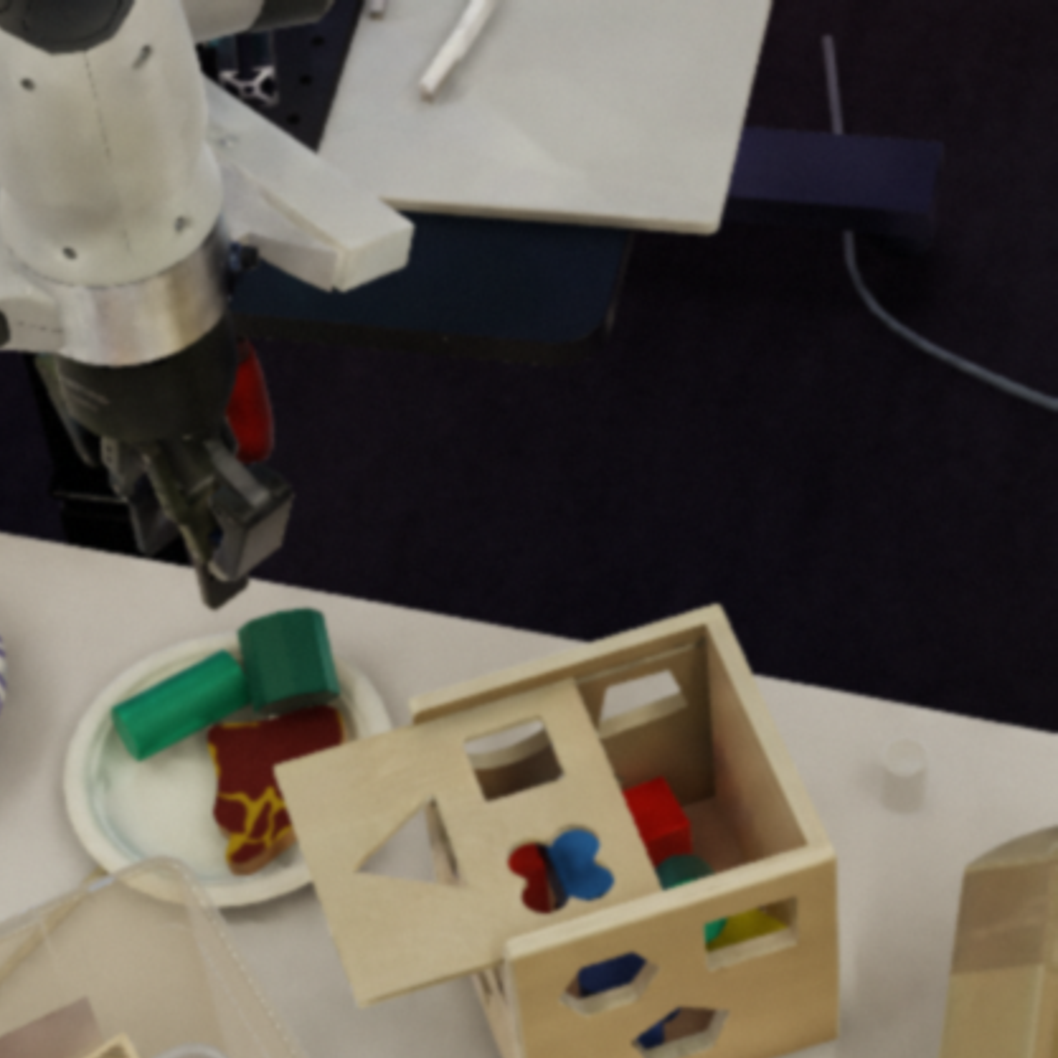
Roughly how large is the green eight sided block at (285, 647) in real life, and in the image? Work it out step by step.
Physical span ≈ 4.7 cm
Edges: (277, 611), (299, 710)
Span in pixels = √((299 - 277)² + (710 - 611)²) = 101 px
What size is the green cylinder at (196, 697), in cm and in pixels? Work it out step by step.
Physical span ≈ 6.4 cm
Edges: (119, 738), (243, 673)
Span in pixels = √((243 - 119)² + (738 - 673)²) = 140 px
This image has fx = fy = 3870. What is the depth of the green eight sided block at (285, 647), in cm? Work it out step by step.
Distance from the camera = focal length × physical span / span in pixels = 3870 × 4.7 / 101 = 180.1 cm
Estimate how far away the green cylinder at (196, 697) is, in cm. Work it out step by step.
Distance from the camera = focal length × physical span / span in pixels = 3870 × 6.4 / 140 = 176.9 cm
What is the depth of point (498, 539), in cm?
279.5
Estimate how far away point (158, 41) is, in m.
1.398
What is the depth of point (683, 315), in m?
2.893
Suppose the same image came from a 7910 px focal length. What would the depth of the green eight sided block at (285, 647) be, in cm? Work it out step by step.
Distance from the camera = focal length × physical span / span in pixels = 7910 × 4.7 / 101 = 368.1 cm
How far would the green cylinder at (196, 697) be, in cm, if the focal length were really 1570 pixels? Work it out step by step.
Distance from the camera = focal length × physical span / span in pixels = 1570 × 6.4 / 140 = 71.8 cm
